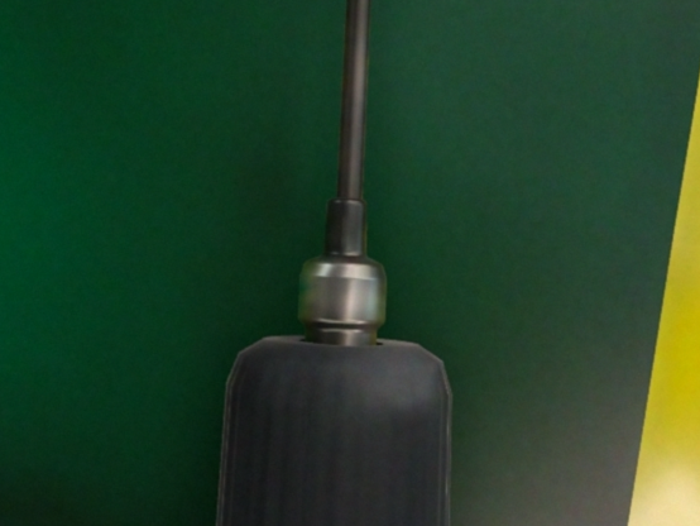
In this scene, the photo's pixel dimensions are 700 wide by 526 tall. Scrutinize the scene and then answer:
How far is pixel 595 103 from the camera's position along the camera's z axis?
0.565ft

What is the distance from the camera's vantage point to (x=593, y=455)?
17.1cm

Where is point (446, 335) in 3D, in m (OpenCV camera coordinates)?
(0.016, 0.012, 0.171)

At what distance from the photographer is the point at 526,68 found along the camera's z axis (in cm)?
17.2

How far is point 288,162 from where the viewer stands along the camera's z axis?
17.2 centimetres

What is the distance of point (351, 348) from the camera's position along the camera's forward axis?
0.130 meters

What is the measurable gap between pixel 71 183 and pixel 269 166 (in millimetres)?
33

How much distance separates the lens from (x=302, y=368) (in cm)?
12.7

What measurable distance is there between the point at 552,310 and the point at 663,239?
0.023 m

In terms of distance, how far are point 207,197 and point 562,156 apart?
0.061 m

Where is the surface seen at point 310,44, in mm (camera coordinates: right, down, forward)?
(-7, -37, 172)

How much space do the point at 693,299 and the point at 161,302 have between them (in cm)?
9.0

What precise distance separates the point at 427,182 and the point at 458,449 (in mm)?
45

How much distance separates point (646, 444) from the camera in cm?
17.1

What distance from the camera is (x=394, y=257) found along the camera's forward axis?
0.562ft

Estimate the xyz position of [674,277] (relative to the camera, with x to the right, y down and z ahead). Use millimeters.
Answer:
(55, 2, 171)

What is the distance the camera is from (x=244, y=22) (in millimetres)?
172
